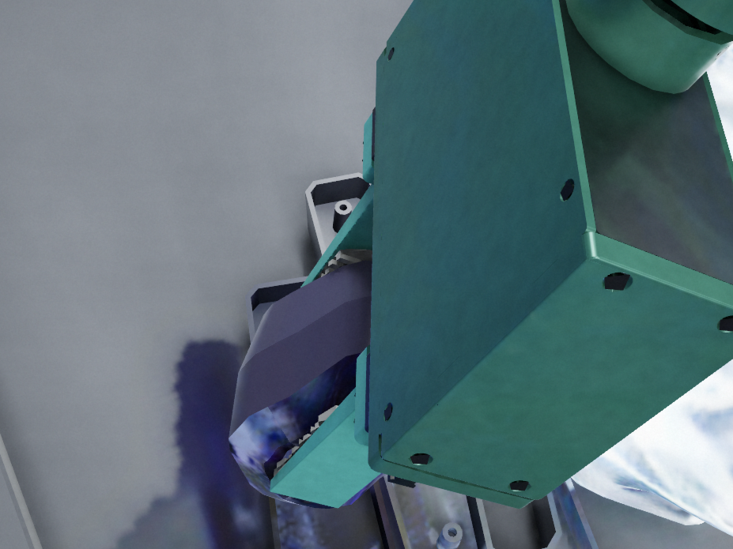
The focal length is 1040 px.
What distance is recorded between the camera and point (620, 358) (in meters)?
0.204

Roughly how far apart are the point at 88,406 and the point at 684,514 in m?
0.255

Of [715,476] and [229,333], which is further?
[229,333]

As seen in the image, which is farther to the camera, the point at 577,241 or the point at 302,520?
the point at 302,520

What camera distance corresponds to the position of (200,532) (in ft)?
1.404

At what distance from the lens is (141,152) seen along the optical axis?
0.525 m

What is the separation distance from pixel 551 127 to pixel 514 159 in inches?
0.54

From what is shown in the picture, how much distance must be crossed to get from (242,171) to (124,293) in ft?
0.289

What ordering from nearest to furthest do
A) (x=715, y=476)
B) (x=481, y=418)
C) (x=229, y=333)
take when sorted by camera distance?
1. (x=481, y=418)
2. (x=715, y=476)
3. (x=229, y=333)

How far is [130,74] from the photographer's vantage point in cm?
55.1

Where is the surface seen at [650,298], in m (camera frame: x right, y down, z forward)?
(0.052, 0.004, 0.190)

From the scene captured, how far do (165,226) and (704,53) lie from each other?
1.088ft

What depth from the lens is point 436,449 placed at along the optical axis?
233mm

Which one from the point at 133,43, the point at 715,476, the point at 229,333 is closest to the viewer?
the point at 715,476

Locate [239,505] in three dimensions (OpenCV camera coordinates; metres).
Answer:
(-0.053, 0.096, 0.435)

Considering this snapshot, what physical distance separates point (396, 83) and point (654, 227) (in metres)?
0.132

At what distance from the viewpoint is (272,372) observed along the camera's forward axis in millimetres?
333

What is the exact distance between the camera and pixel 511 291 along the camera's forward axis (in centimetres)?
20.3

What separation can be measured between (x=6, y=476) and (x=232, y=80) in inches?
9.71

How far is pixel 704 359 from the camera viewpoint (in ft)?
0.670

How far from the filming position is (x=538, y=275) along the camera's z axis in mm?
195

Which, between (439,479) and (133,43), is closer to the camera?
(439,479)

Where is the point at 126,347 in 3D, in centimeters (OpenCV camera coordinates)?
(-10.8, 3.3, 46.9)
